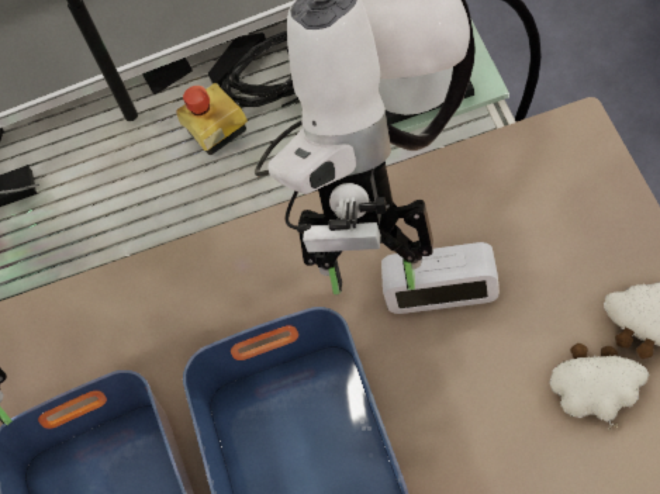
Input: Given point column 625, row 407 and point column 123, row 169, return the one farther from the camera.
Output: Point column 123, row 169, it's more distant.
Input: Any idea how far the blue basket at column 318, row 472 is from point column 431, row 285?
Output: I'd say 0.25 m.
Input: How far into the scene is the blue basket at column 318, row 472, counting from the camera?
Output: About 1.26 m.
Input: How far is it from point column 123, row 169 over to point column 331, row 325?
Output: ~0.60 m
Input: What distance is point column 331, row 325 from the camera at?
Output: Estimated at 1.30 m.
